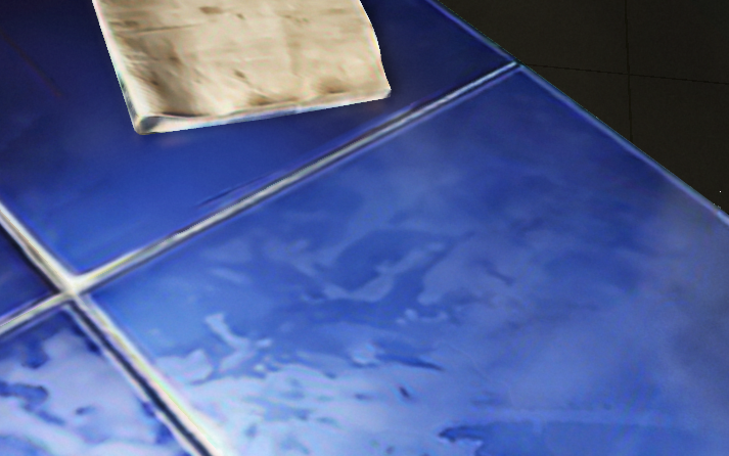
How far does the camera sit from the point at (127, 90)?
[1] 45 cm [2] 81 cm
[2]

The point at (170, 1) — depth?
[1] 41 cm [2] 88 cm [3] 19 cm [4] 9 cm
[2]

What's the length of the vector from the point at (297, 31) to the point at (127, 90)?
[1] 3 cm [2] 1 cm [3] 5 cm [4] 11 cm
[4]

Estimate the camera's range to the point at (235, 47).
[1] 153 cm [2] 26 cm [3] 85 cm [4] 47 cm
[3]

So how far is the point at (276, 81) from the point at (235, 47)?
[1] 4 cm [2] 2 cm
[1]

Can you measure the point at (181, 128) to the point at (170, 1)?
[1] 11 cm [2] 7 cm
[1]

